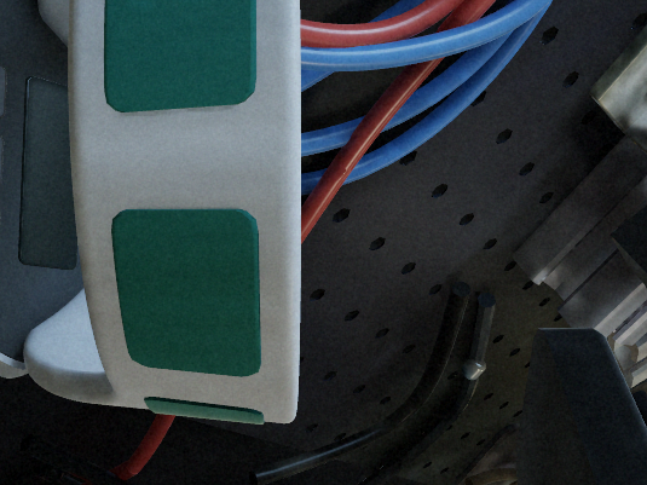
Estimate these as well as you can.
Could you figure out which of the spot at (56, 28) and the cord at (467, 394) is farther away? The cord at (467, 394).
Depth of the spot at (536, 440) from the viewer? 0.091 metres.
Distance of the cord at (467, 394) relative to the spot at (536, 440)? 0.308 metres.
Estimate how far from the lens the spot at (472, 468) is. 0.493 metres.
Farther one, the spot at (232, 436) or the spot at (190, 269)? The spot at (232, 436).
